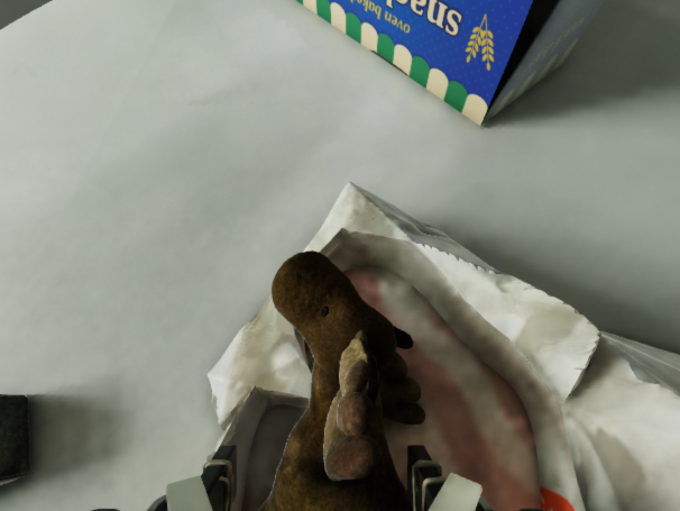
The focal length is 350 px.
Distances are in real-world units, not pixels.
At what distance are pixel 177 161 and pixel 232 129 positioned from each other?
5.3 centimetres

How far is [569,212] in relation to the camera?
271mm

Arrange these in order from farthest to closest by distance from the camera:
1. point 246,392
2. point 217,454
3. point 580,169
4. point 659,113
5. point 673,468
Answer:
1. point 659,113
2. point 580,169
3. point 246,392
4. point 217,454
5. point 673,468

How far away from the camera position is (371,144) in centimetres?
29.7

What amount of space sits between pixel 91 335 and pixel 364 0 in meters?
0.336

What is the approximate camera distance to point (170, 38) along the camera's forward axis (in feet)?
1.145

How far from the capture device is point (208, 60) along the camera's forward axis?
337 millimetres

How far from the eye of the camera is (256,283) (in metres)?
0.248

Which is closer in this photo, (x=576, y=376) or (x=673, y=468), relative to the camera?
(x=673, y=468)

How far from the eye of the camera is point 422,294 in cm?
24.1

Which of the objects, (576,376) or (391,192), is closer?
(576,376)

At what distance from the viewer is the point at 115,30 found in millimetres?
354

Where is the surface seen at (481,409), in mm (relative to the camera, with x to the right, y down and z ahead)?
(87, 94, 212)

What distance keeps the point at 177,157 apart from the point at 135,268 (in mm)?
100

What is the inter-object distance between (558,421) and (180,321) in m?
0.231

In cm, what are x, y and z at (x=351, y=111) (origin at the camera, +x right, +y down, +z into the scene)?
(1.0, -12.4, 31.1)

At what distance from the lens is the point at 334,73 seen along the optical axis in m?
0.329

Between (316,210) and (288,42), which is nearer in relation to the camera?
(316,210)

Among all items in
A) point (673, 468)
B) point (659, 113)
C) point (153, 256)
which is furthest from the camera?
point (659, 113)

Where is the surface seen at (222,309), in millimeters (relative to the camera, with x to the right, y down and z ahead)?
(-81, 38, 240)

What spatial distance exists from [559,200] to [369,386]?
0.754 ft

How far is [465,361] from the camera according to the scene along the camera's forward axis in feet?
0.734

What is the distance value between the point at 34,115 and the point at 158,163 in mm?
133
